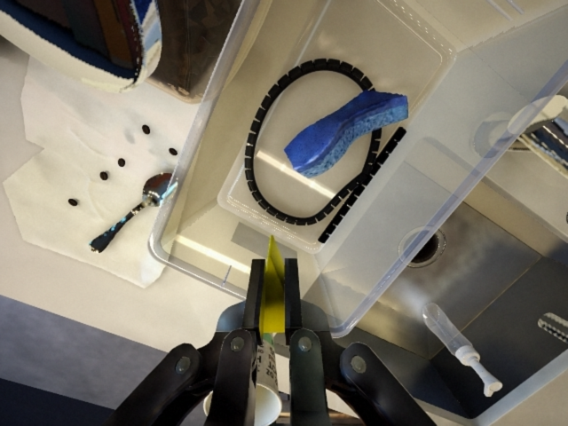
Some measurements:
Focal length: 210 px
point-to-point distance the spot at pixel 10,239–the clear soap pump bottle seen at 437,327 (cm) ... 82.6
point-to-point distance the blue sponge seen at 307,154–the metal spoon seen at 155,188 (cm) ... 19.6
point-to-point distance the spot at pixel 515,159–the black slotted strip seen at 349,201 (cm) ... 22.5
point-to-point distance the spot at pixel 448,272–the spot at pixel 138,240 (cm) ... 67.7
